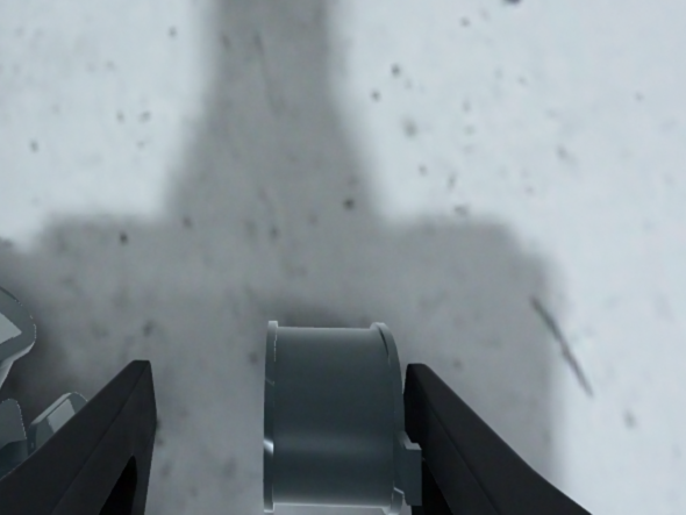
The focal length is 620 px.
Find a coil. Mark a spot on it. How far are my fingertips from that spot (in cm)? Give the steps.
Where the fingertips would meet: pixel (277, 389), depth: about 10.6 cm
Coil: pixel (324, 442), depth: about 8.9 cm
Forward = object depth - fingertip depth = 8.9 - 10.6 = -1.7 cm
Right of the fingertips: about 0.6 cm
Down from the fingertips: about 0.2 cm
Distance = sqrt(forward^2 + right^2 + down^2) = sqrt((-1.7)^2 + 0.6^2 + 0.2^2) = 1.8 cm
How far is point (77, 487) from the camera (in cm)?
7.0
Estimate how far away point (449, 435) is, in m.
0.078
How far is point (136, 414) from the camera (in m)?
0.094
